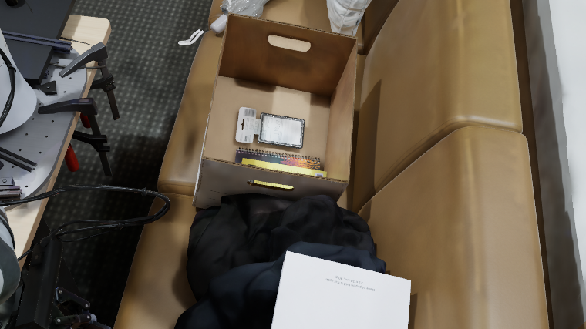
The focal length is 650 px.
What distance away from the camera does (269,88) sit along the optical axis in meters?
1.734

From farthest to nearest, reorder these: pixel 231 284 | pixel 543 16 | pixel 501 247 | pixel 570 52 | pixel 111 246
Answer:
pixel 111 246 > pixel 543 16 > pixel 570 52 > pixel 231 284 > pixel 501 247

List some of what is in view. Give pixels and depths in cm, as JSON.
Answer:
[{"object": "blister pack", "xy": [287, 129], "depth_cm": 166.2}]

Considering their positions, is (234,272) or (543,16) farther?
(543,16)

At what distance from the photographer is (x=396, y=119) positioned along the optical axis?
4.840 feet

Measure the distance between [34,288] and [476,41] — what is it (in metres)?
1.005

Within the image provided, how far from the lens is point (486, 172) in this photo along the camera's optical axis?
1.188 m

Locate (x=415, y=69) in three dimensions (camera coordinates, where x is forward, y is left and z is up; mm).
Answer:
(1478, -278, 216)

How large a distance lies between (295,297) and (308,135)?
67.5cm

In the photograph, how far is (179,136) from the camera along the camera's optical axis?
168.3 centimetres

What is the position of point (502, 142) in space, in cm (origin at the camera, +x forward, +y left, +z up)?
(123.5, -39.6, 4.2)

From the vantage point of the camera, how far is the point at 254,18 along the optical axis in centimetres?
150.1

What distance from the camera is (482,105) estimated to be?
1281 millimetres

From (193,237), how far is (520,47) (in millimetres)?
1176

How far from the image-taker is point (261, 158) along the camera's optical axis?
5.326ft

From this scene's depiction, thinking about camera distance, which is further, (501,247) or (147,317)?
(147,317)

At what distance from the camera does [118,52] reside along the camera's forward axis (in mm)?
2458

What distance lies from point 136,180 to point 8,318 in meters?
1.321
